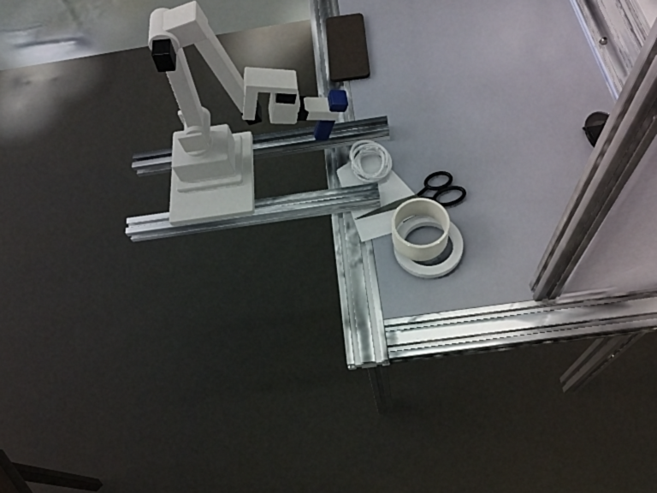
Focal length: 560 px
Operator: Looking at this photo, what's the depth of the scissors at pixel column 389, row 207?
Robot: In this image, the depth of the scissors at pixel column 389, row 207 is roughly 892 mm.
Operator: depth of the point at column 488, row 151
Robot: The distance from the camera to the point at column 488, row 151 comes out to 925 mm.
Operator: Of the two, the point at column 627, row 11 and the point at column 607, row 157, which one is farther back?
Robot: Between the point at column 627, row 11 and the point at column 607, row 157, the more distant from the lens is the point at column 627, row 11.
